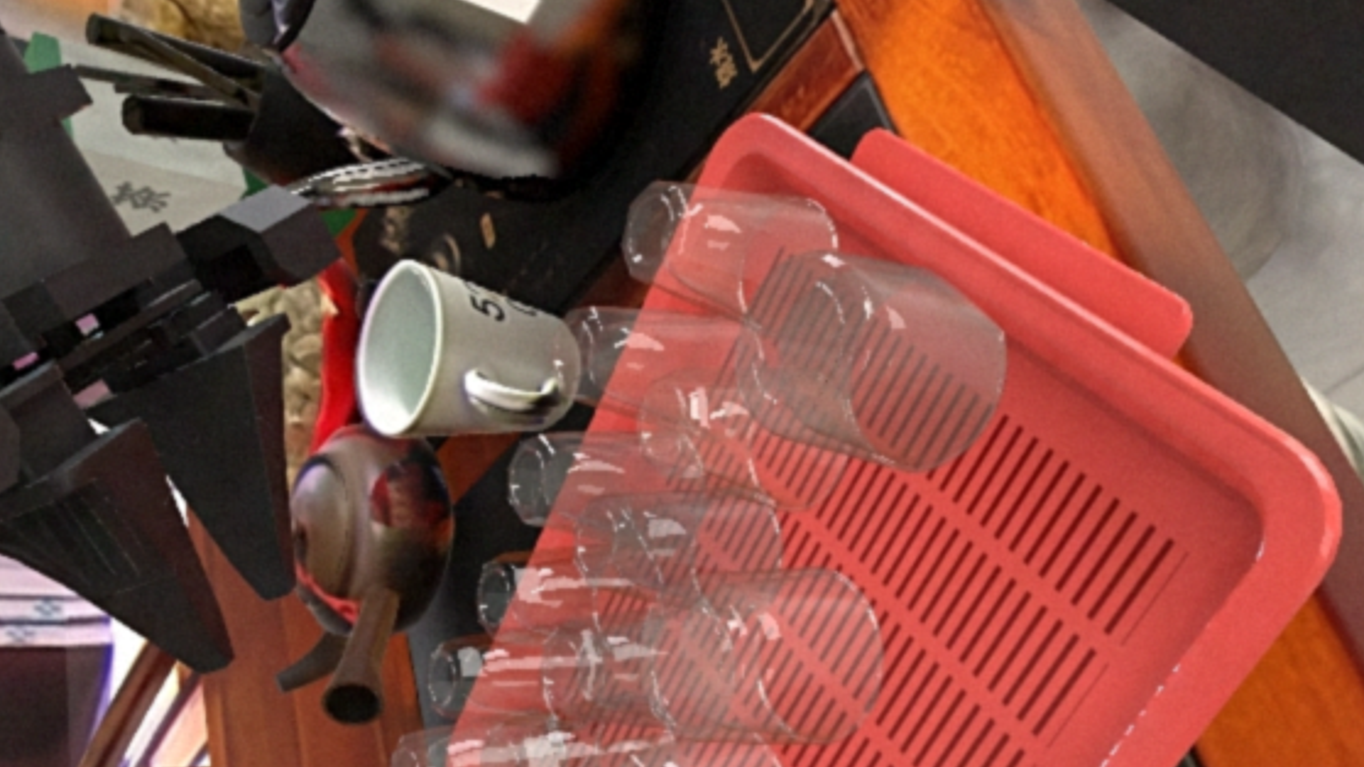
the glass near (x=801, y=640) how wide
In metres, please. 0.050 metres
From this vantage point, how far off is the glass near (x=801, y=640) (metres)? 0.327 metres
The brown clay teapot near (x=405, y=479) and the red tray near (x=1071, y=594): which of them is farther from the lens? the brown clay teapot
